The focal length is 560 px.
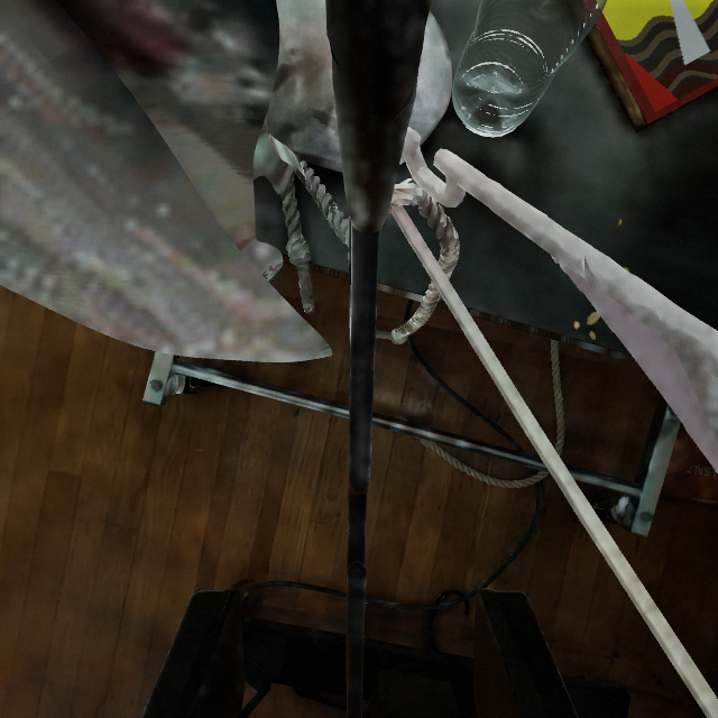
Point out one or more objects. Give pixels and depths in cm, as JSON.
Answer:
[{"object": "white coat hanger", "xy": [635, 312], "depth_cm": 11.3}, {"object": "beige cord", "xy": [497, 481], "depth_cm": 88.1}, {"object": "clothes rack", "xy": [646, 484], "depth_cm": 77.1}]

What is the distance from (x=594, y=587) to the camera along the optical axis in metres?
0.897

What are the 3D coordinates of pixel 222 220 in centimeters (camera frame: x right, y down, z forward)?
(-3.4, -3.5, 14.0)

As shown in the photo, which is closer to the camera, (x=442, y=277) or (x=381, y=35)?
(x=381, y=35)

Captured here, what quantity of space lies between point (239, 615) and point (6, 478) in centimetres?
98.0

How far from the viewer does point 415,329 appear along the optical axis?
1.600ft

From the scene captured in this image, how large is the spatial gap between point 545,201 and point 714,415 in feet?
1.186

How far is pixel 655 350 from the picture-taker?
118mm

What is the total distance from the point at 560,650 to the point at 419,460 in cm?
38.4

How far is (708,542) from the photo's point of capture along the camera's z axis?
896 mm

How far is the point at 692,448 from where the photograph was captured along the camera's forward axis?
871mm

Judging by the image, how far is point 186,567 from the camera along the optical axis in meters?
0.895

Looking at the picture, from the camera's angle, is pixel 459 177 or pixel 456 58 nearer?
pixel 459 177

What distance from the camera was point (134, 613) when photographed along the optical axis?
0.896 metres

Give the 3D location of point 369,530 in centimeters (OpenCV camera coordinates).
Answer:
(1.7, 27.5, 89.4)

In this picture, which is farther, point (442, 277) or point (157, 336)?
point (442, 277)

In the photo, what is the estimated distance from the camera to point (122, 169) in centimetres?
6.1

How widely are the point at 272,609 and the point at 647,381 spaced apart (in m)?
0.705
